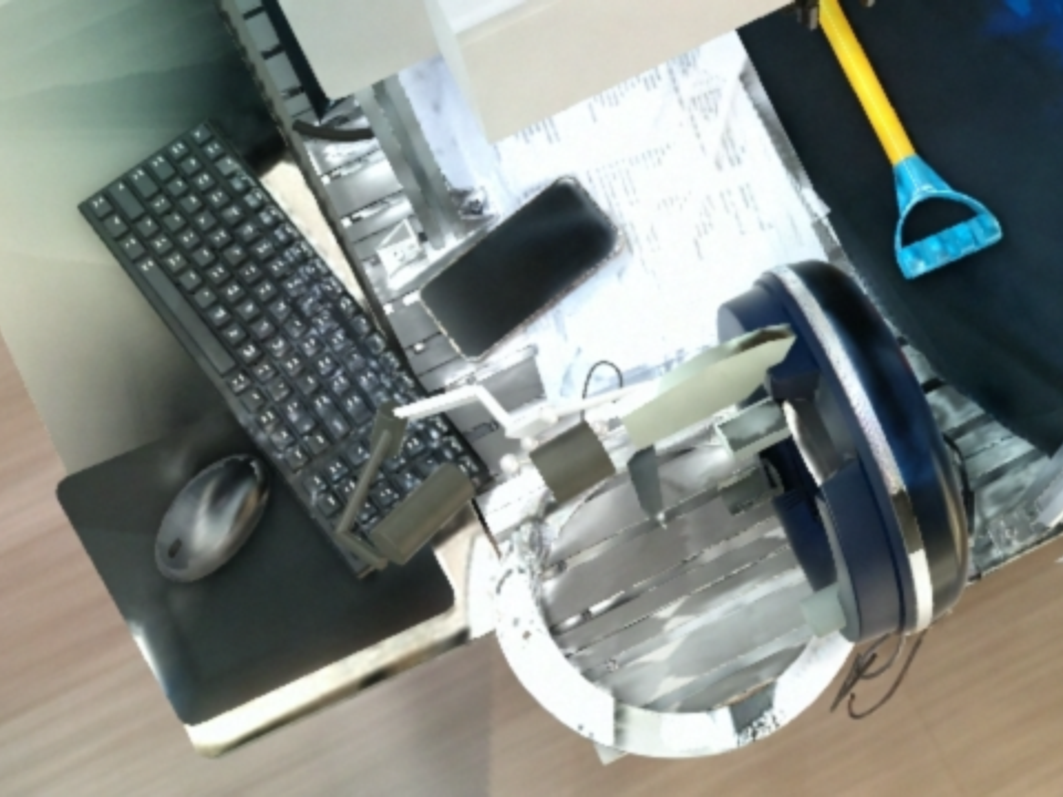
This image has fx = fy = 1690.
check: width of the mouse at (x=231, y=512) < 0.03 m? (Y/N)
N.
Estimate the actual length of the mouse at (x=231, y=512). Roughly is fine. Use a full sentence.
At full length, the mouse at (x=231, y=512) measures close to 0.1 m.
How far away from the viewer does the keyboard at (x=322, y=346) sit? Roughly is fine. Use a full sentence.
The keyboard at (x=322, y=346) is at a depth of 1.3 m.
